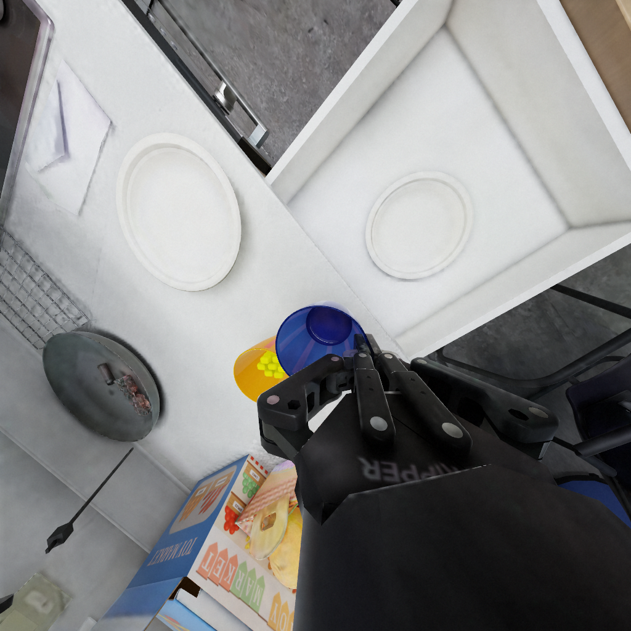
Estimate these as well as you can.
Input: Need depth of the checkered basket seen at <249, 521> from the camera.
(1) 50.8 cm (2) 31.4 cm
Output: 2
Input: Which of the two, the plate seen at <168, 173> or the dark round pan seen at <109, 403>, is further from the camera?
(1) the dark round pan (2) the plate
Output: 1
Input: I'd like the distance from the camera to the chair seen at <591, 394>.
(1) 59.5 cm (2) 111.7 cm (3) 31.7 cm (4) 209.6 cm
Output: 1
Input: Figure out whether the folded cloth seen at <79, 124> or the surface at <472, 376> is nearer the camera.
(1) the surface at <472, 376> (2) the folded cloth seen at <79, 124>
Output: 2
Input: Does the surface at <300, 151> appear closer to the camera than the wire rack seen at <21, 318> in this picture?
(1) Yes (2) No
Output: 1
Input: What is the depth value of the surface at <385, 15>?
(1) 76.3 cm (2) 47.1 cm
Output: 1
